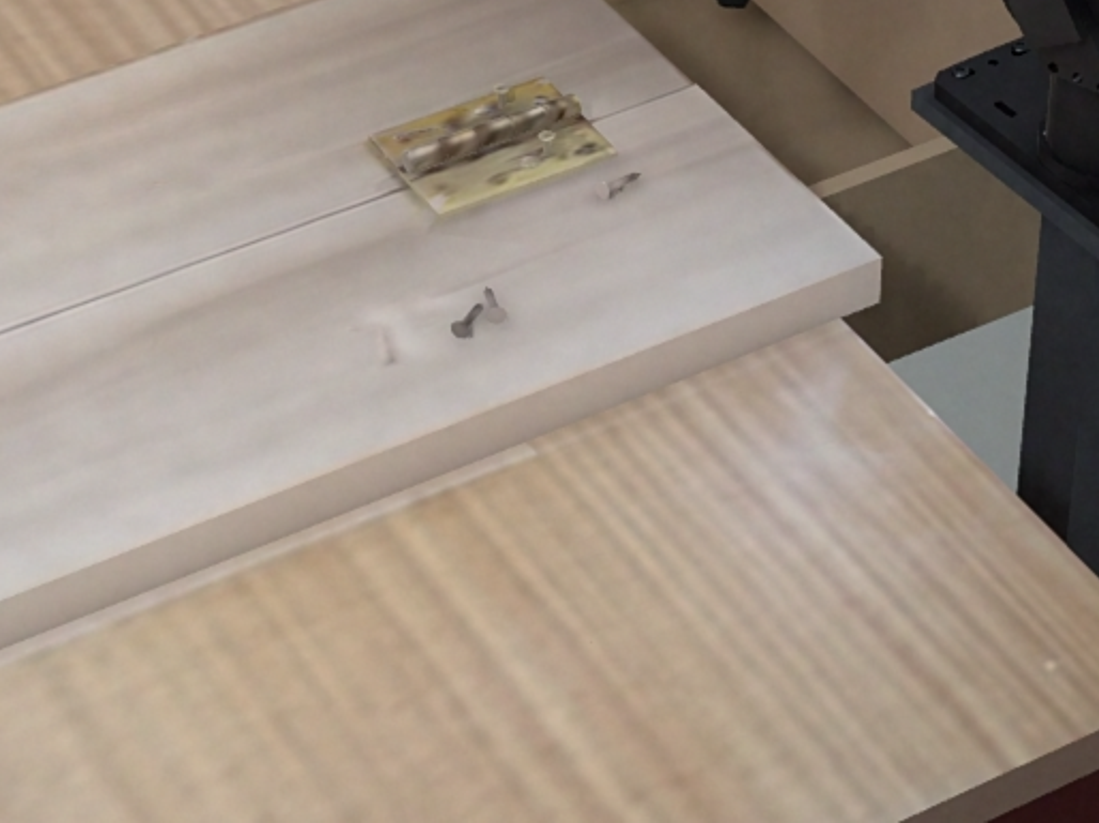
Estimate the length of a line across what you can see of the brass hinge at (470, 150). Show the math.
True size ≈ 9.8 cm
Endpoints: (402, 175), (581, 112)
Size in the image = √((581 - 402)² + (175 - 112)²) = 190 px
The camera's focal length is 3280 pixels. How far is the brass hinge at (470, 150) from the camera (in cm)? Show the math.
Depth = focal length · true size / size in the image = 3280 · 9.8 / 190 = 169.2 cm
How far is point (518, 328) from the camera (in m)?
1.52
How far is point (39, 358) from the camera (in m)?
1.52
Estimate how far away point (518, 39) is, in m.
1.71
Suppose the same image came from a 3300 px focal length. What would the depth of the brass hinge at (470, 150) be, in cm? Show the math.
Depth = focal length · true size / size in the image = 3300 · 9.8 / 190 = 170.2 cm
